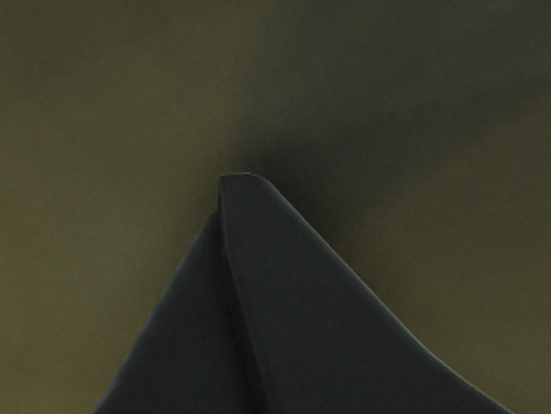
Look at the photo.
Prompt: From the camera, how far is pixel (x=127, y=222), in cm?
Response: 9.2cm

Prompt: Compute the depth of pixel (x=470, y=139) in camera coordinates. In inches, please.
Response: 3.0in

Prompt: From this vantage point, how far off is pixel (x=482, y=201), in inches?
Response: 3.1in

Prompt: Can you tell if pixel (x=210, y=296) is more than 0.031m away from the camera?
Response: Yes

